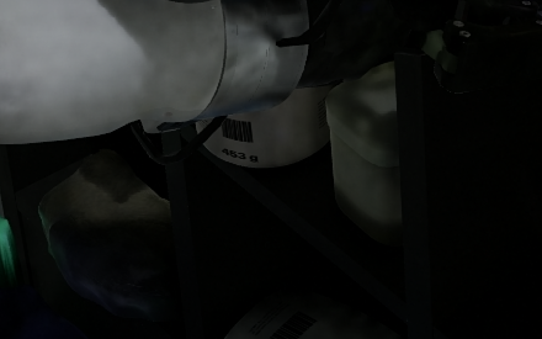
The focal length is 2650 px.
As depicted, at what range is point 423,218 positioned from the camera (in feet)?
4.818

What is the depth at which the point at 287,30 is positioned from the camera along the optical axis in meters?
1.170

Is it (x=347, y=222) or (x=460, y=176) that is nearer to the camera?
(x=460, y=176)

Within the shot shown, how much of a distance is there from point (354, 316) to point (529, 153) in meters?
0.329

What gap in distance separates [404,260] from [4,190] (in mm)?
567

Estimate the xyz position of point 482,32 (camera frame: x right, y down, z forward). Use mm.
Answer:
(96, -62, 1211)

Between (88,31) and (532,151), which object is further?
(532,151)

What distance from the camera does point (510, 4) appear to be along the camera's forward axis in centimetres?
124.5

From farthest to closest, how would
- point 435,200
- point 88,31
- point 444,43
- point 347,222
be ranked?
point 347,222, point 435,200, point 444,43, point 88,31

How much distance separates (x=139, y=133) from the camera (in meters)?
1.265

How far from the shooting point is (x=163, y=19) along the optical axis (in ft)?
3.727

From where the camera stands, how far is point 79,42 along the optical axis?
3.637 ft

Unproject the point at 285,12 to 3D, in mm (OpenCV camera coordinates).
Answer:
(6, -69, 1169)

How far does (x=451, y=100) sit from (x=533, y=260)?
0.524 ft

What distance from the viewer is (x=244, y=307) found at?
5.954ft

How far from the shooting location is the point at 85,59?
1111 mm

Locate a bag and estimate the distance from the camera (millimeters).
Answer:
(88, 243), 1863 millimeters

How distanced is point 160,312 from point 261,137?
0.280 meters
